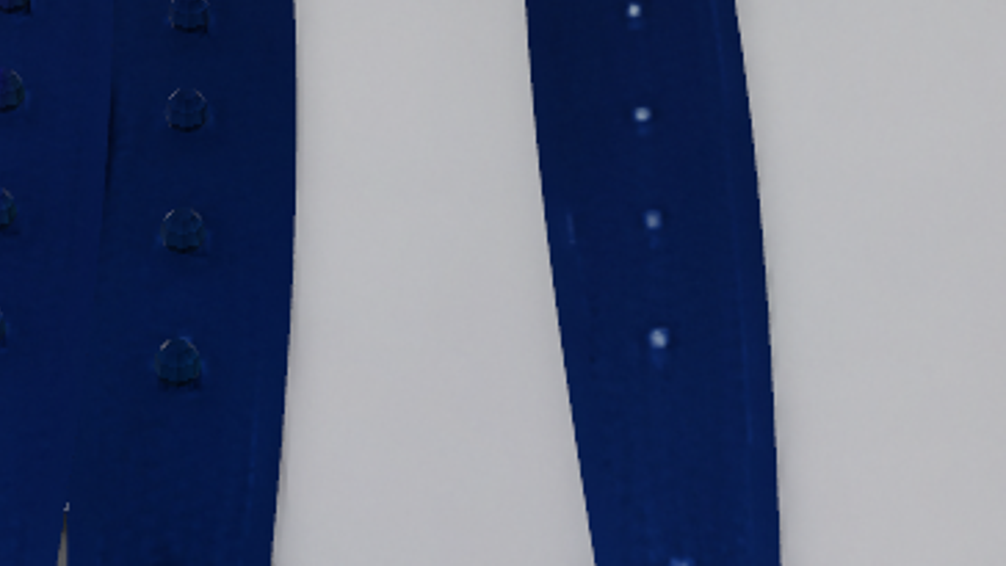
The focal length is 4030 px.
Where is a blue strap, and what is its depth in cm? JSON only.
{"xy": [620, 225], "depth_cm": 82.0}
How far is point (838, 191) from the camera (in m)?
0.83
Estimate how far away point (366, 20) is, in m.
0.88
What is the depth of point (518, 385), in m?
0.78
